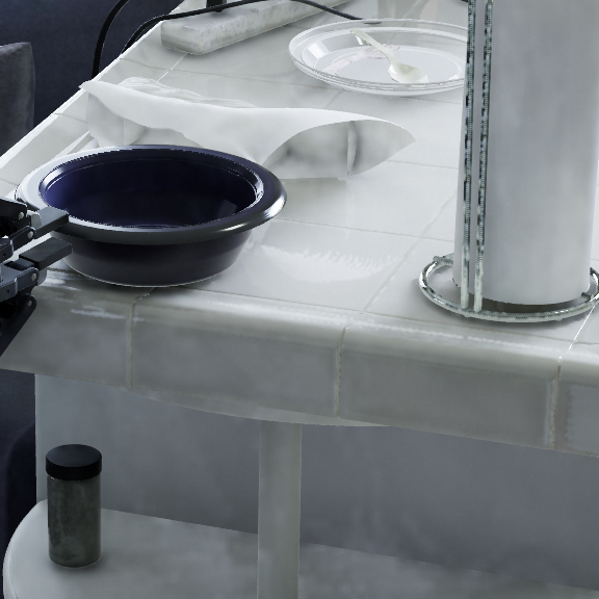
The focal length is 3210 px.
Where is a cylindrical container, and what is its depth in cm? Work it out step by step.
Location: (73, 502)
Opposite edges: (47, 520), (100, 519)
Size in pixels = √((100 - 47)² + (520 - 519)²) = 53 px
Real size ≈ 4.2 cm
Distance from the camera = focal length · real size / size in pixels = 3210 · 4.2 / 53 = 254.4 cm
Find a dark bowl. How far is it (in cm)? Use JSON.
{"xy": [130, 193], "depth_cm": 241.1}
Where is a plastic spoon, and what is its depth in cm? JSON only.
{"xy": [407, 73], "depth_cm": 272.5}
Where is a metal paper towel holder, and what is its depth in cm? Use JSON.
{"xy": [593, 302], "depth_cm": 226.2}
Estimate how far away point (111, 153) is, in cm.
240.3
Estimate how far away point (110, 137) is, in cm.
258.6
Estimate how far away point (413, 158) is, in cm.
255.3
